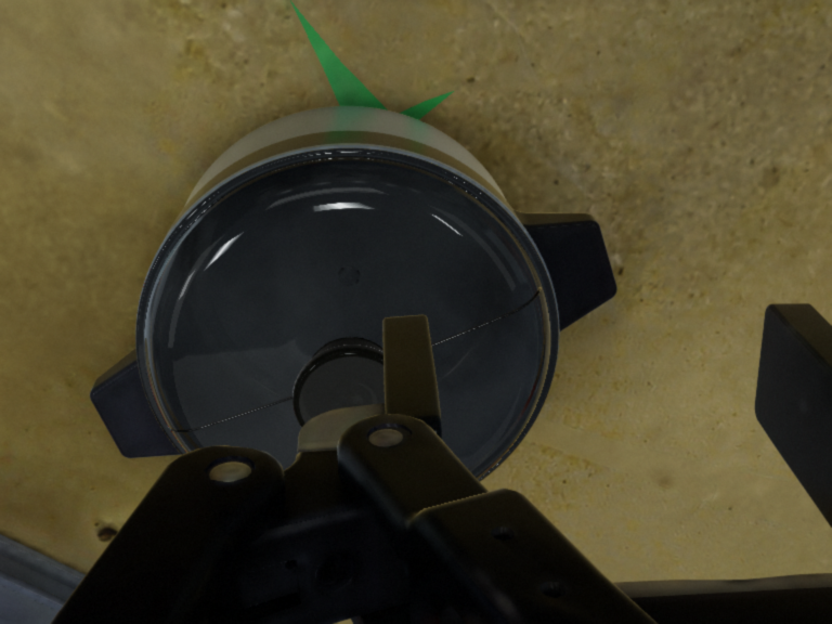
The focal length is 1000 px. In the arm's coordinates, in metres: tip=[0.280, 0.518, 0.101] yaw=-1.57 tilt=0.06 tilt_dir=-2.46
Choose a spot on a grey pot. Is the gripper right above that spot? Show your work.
Grey pot: pixel (594, 285)
Going straight down, the gripper lands at: (467, 105)
Error right in the picture ≈ 0.030 m
Error up in the picture ≈ -0.040 m
Picture right, in the arm's axes = (cos(yaw), sin(yaw)) = (cos(-1.57), sin(-1.57)) = (0.001, -1.000)
Picture up, in the arm's axes = (-sin(yaw), cos(yaw)) = (1.000, 0.001)
Move = error right × picture right + error up × picture up = 0.030 × (0.001, -1.000) + (-0.040) × (1.000, 0.001) = (-0.040, -0.030) m
Goal = tip + move = (0.280, 0.518) + (-0.040, -0.030) = (0.240, 0.488) m
Distance to move = √((-0.040)² + (-0.030)²) = 0.050 m
Lined up (within 0.02 m)? 0.050 ≥ 0.02, so no
